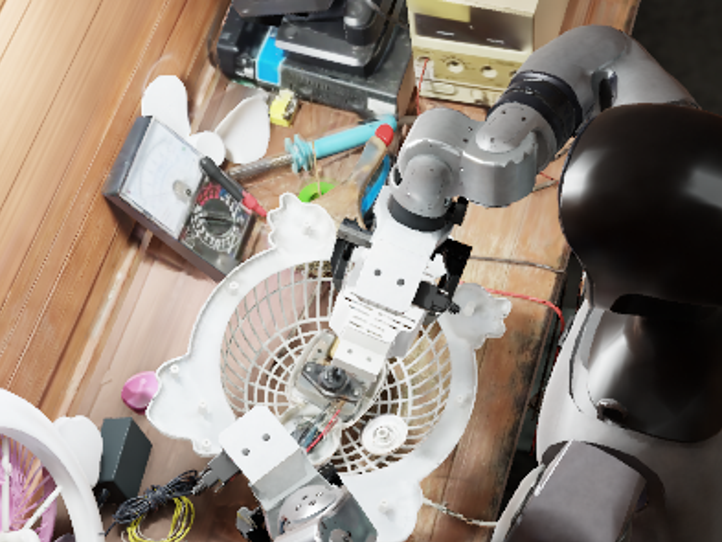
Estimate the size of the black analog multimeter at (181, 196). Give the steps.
Real size ~ 15.5 cm
Edge pixels: (121, 149), (245, 246)
Apparent size = sqrt((245 - 121)**2 + (246 - 149)**2) = 157 px
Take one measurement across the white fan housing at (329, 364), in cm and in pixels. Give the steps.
Real size ~ 25.8 cm
Edge pixels: (205, 302), (462, 432)
Apparent size = sqrt((462 - 205)**2 + (432 - 302)**2) = 288 px
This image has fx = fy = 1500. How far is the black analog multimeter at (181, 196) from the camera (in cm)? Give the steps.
Distance = focal length * real size / apparent size = 1500 * 15.5 / 157 = 148.1 cm
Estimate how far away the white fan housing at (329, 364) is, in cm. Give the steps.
Distance = focal length * real size / apparent size = 1500 * 25.8 / 288 = 134.4 cm
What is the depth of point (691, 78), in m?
2.494
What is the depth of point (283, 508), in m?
1.111
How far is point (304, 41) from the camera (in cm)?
154.9
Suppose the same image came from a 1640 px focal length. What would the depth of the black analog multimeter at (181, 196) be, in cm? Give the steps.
Distance = focal length * real size / apparent size = 1640 * 15.5 / 157 = 161.9 cm
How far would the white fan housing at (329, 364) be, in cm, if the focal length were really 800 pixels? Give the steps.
Distance = focal length * real size / apparent size = 800 * 25.8 / 288 = 71.7 cm
